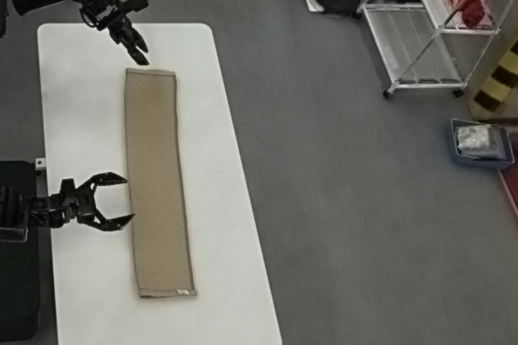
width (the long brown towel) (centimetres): 17
